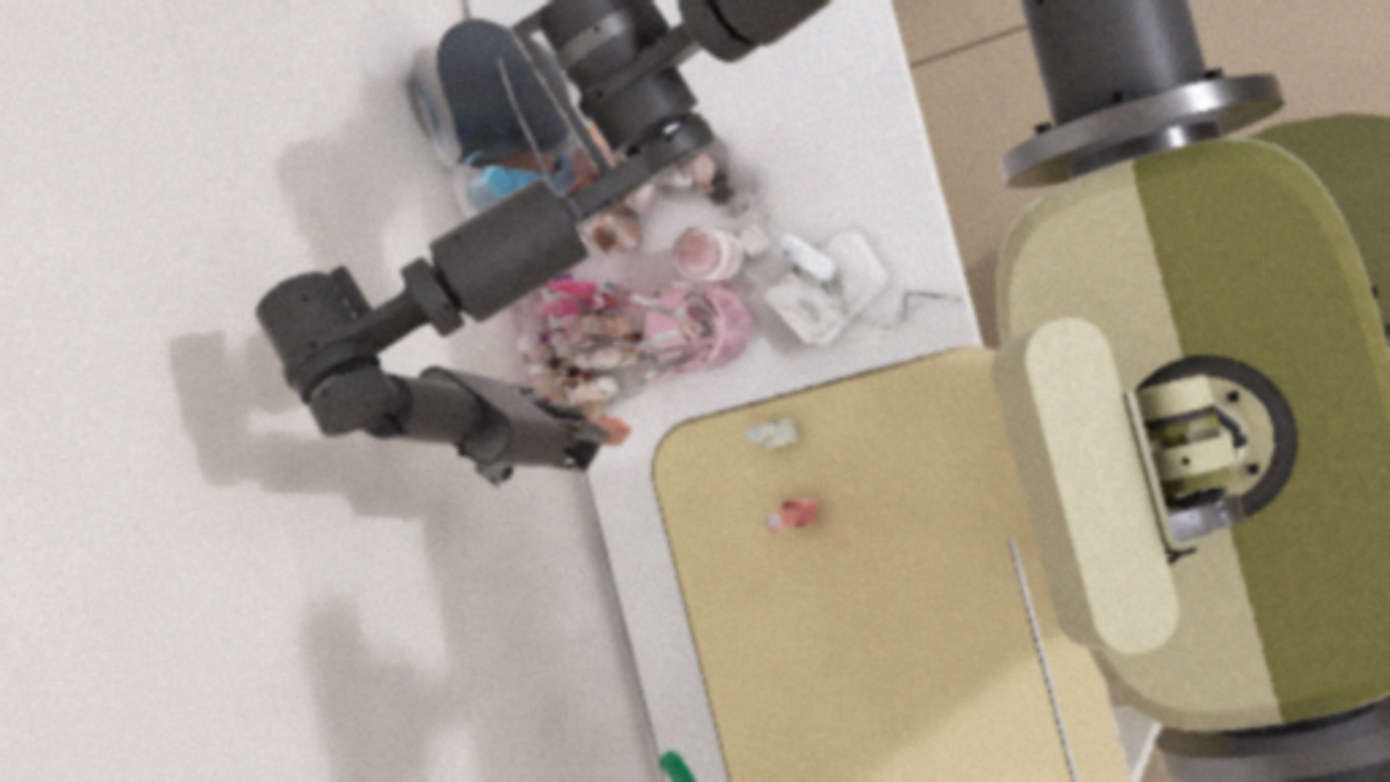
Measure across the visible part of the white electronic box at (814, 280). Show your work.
Real span ≈ 11.6 cm
Edge pixels: (779, 316), (860, 235)
Apparent span = √((860 - 779)² + (316 - 235)²) = 115 px
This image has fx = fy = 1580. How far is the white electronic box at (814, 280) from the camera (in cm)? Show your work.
Depth = focal length × real span / apparent span = 1580 × 11.6 / 115 = 159.4 cm
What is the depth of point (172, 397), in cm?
117.4
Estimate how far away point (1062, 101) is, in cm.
93.0
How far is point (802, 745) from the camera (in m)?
1.374
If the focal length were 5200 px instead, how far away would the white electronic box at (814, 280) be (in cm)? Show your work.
Depth = focal length × real span / apparent span = 5200 × 11.6 / 115 = 524.5 cm
